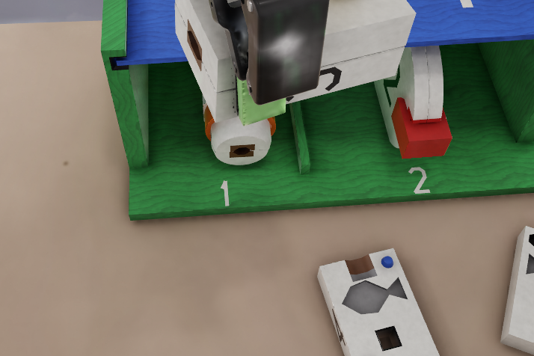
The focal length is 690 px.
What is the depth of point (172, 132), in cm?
67.5
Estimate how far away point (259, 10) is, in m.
0.237
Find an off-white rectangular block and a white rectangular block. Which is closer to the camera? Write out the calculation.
Off-white rectangular block: pixel (352, 66), depth ≈ 34.3 cm
White rectangular block: pixel (390, 307), depth ≈ 55.7 cm
Compare the depths: 34.3 < 55.7
Closer to the camera: off-white rectangular block
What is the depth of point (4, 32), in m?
0.777
